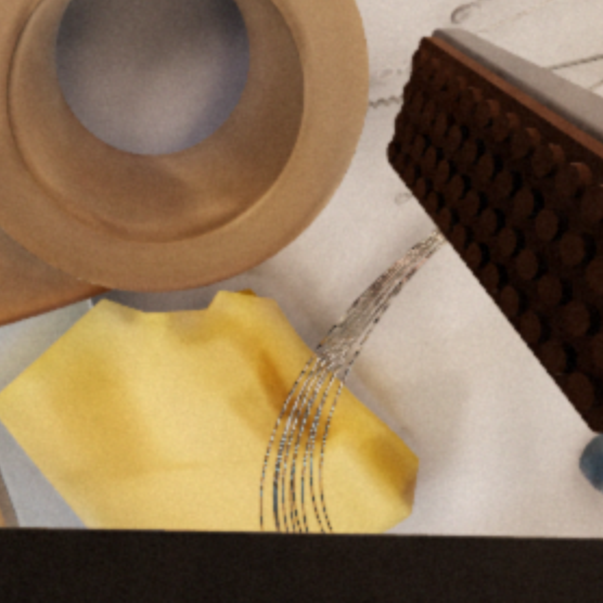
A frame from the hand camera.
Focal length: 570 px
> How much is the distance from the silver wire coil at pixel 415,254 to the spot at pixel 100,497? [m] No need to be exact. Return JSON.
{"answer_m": 0.11}
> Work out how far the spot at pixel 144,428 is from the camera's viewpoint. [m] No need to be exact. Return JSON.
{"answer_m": 0.16}
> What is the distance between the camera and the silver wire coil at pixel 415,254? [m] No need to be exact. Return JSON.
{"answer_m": 0.14}
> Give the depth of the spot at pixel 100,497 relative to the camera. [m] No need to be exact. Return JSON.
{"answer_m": 0.17}
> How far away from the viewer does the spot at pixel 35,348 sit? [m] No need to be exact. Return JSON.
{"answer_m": 0.14}
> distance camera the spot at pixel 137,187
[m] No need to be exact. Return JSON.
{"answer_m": 0.11}
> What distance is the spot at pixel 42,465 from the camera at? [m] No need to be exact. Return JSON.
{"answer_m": 0.16}
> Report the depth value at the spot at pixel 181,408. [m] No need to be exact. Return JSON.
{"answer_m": 0.15}
